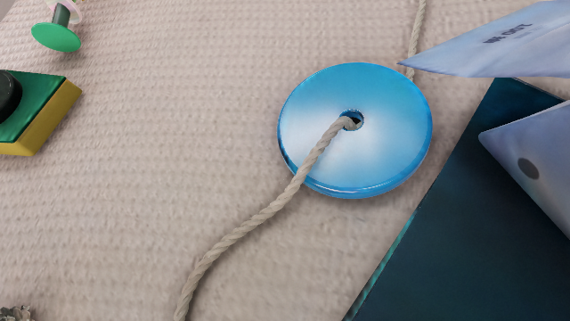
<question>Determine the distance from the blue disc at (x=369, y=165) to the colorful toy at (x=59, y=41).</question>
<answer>Around 0.30m.</answer>
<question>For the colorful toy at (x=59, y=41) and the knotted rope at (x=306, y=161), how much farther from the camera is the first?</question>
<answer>The gap is 0.10m.</answer>
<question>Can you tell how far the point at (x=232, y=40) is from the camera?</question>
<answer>Somewhere near 0.34m.</answer>
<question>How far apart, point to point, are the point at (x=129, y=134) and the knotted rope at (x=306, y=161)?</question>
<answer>That's roughly 0.15m.</answer>
